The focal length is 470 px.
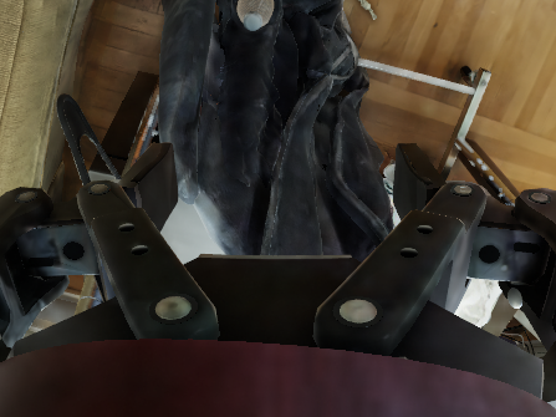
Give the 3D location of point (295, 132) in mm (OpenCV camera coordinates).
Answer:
(24, -103, 636)

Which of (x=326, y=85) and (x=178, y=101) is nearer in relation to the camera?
(x=178, y=101)

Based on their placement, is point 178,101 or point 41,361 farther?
point 178,101

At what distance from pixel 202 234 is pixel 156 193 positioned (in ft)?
2.04

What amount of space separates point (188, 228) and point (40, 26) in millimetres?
374

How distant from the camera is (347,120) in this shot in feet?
2.91

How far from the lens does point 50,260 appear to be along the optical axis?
110mm

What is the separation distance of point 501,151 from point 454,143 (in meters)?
0.29

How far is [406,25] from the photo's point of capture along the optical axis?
40.44 inches

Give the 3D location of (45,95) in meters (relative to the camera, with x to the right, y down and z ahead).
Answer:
(-0.360, -0.160, 0.655)

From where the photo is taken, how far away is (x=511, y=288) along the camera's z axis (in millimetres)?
107

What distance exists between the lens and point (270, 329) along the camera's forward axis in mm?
71

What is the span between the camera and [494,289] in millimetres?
875

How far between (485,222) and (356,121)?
0.82m

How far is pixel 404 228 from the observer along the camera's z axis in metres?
0.09

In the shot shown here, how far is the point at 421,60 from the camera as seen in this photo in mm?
1083

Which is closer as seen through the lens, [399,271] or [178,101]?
[399,271]
